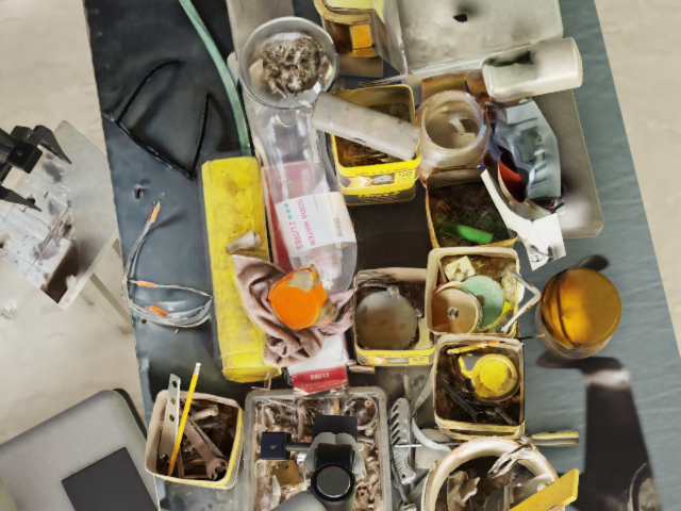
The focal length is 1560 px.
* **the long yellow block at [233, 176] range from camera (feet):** 8
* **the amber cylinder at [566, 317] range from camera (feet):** 8
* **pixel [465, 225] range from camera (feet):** 8
